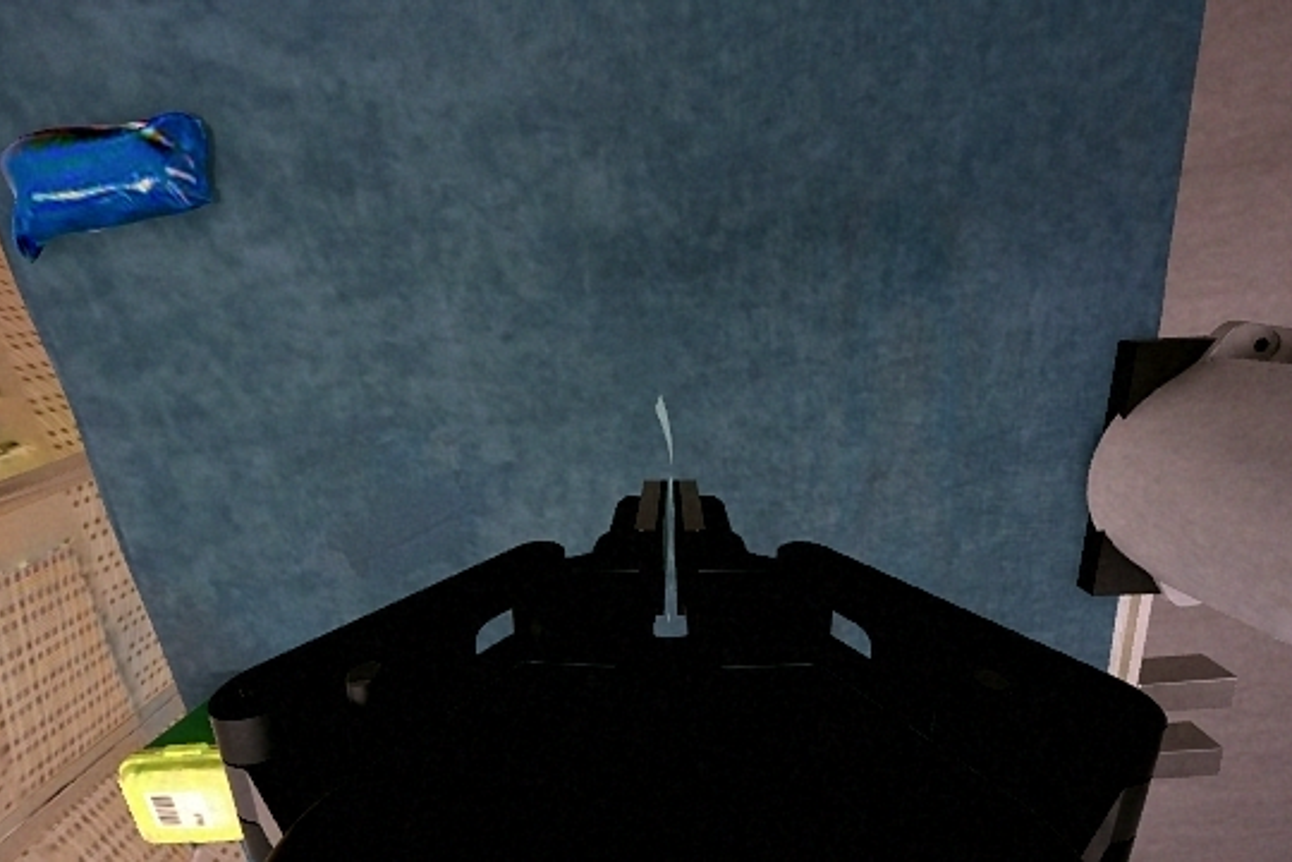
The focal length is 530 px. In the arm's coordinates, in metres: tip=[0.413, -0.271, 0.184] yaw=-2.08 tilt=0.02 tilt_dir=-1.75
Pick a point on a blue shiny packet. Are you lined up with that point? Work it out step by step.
Blue shiny packet: at (63, 171)
Spot straight below the gripper: (665, 395)
Offset right in the image ≈ -0.335 m
Offset up in the image ≈ 0.136 m
Image right, in the arm's axes = (cos(yaw), sin(yaw)) = (cos(-2.08), sin(-2.08)) = (-0.487, -0.873)
Image up, in the arm's axes = (-sin(yaw), cos(yaw)) = (0.873, -0.487)
Move = offset right × image right + offset up × image up = -0.335 × (-0.487, -0.873) + 0.136 × (0.873, -0.487) = (0.282, 0.226) m
Target = tip + move = (0.413, -0.271) + (0.282, 0.226) = (0.695, -0.045) m
Length of the move = √(0.282² + 0.226²) = 0.361 m
Lined up (within 0.02 m)? 0.361 ≥ 0.02, so no
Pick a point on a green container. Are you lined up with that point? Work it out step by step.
Green container: at (192, 733)
Spot straight below the gripper: (665, 395)
Offset right in the image ≈ -0.330 m
Offset up in the image ≈ -0.224 m
Image right, in the arm's axes = (cos(yaw), sin(yaw)) = (cos(-2.08), sin(-2.08)) = (-0.487, -0.873)
Image up, in the arm's axes = (-sin(yaw), cos(yaw)) = (0.873, -0.487)
Move = offset right × image right + offset up × image up = -0.330 × (-0.487, -0.873) + (-0.224) × (0.873, -0.487) = (-0.035, 0.397) m
Target = tip + move = (0.413, -0.271) + (-0.035, 0.397) = (0.378, 0.126) m
Length of the move = √((-0.035)² + 0.397²) = 0.399 m
Lined up (within 0.02 m)? 0.399 ≥ 0.02, so no
